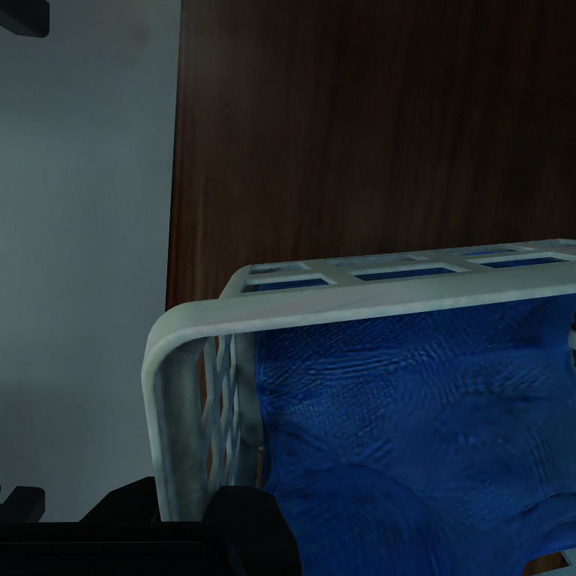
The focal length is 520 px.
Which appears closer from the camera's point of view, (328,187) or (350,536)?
(350,536)

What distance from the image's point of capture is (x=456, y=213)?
18.3 cm

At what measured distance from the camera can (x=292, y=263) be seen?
13.8 cm

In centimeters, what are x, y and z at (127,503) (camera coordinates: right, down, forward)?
(-2.9, 3.9, 9.3)

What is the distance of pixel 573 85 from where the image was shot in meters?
0.176

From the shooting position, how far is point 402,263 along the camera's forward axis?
0.417ft

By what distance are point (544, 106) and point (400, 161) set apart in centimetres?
5.3

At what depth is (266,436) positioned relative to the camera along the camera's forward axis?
5.98 inches

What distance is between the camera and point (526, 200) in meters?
0.183

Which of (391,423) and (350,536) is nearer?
(350,536)

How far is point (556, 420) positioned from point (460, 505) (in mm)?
42

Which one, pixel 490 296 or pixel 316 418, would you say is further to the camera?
pixel 316 418

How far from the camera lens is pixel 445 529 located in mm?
134

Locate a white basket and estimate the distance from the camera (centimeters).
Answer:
(163,375), 8.0 centimeters

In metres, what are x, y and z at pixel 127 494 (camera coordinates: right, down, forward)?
(-0.030, 0.038, 0.096)

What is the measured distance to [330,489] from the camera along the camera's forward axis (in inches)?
5.38

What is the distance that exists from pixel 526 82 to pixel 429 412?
11.5 cm

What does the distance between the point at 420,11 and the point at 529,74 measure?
4.3 cm
